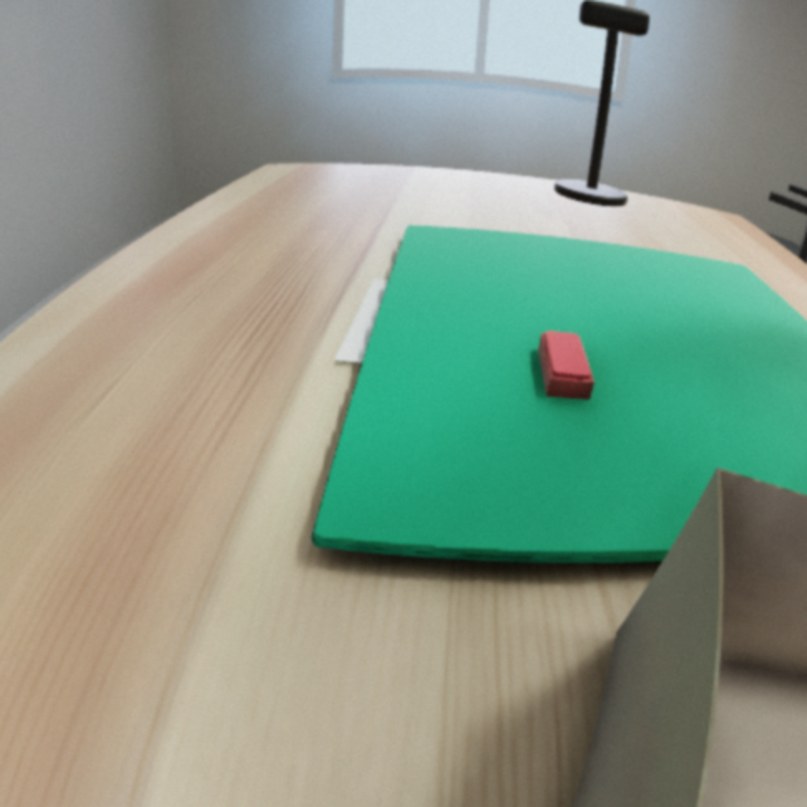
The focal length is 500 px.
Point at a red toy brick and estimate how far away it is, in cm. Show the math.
Location: (563, 371)
Edge pixels: (541, 370), (587, 361)
Apparent size = √((587 − 541)² + (370 − 361)²) = 47 px
True size ≈ 1.7 cm
Distance from the camera = focal length × true size / apparent size = 500 × 1.7 / 47 = 18.1 cm
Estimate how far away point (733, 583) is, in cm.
8.5
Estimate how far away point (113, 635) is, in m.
0.095
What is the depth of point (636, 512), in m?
0.129
